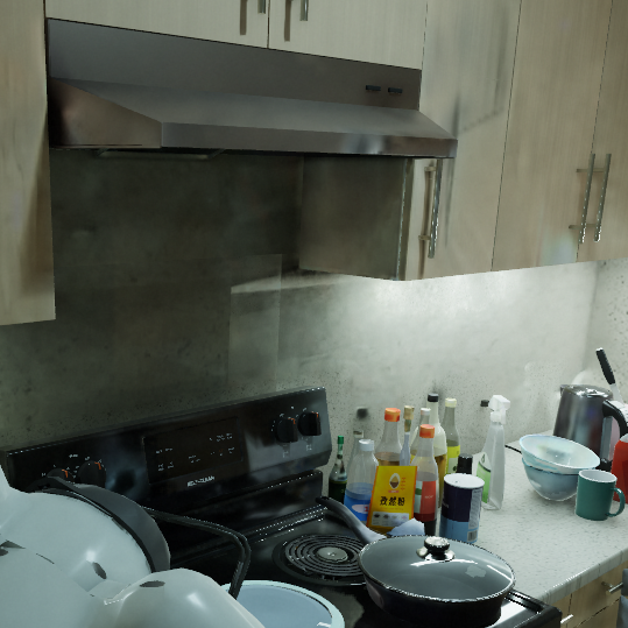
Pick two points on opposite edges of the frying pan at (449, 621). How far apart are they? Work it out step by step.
Actual size ≈ 20.2 cm
Opposite edges: (371, 597), (494, 615)
Size in the image = sqrt((494 - 371)^2 + (615 - 597)^2) = 124 px
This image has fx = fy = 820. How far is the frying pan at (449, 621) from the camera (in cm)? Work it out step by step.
Depth = focal length * actual size / size in the image = 820 * 20.2 / 124 = 133.6 cm
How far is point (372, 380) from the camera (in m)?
2.07
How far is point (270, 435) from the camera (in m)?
1.71
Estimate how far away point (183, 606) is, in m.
0.45
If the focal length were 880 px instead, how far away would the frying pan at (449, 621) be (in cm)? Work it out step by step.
Depth = focal length * actual size / size in the image = 880 * 20.2 / 124 = 143.4 cm
